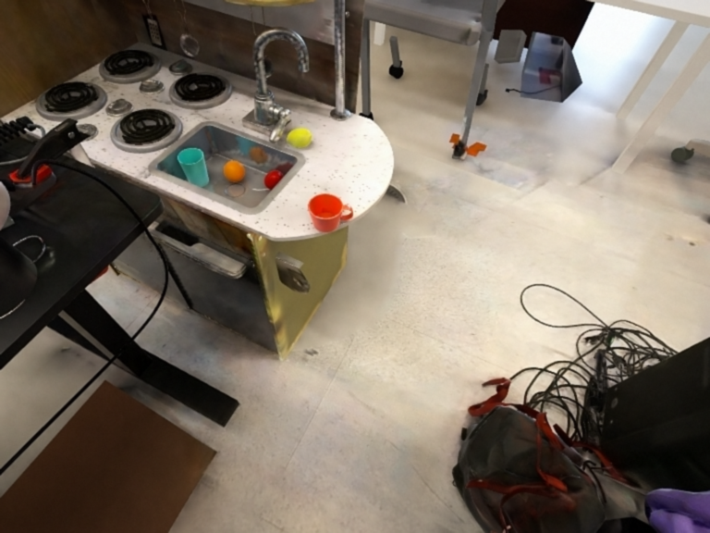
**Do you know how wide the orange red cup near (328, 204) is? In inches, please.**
2.4 inches

